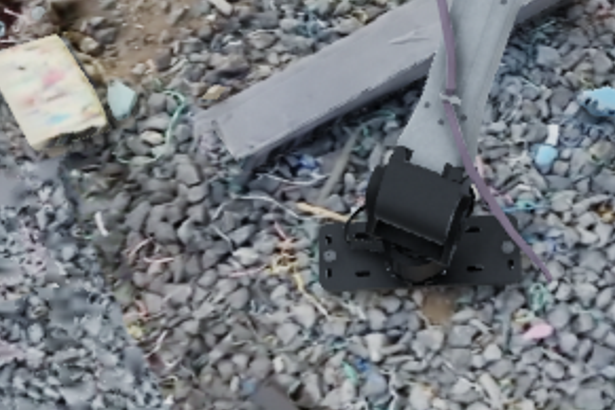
the flecked cream block near 47,79 width (mm): 90
camera depth of the long grey beam near 349,75 (mm): 870
